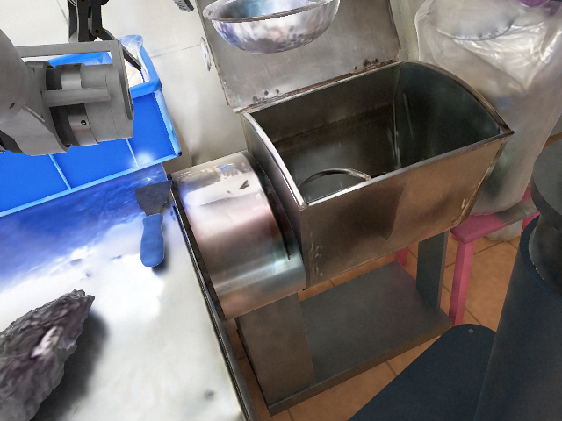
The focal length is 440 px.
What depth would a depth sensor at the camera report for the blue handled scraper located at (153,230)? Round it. Roughly 24 inches
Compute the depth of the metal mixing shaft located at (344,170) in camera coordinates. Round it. Roughly 36 inches
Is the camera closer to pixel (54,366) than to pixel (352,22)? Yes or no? Yes
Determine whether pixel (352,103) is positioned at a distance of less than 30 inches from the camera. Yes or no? No
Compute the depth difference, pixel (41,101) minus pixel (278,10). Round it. Roughly -13 inches
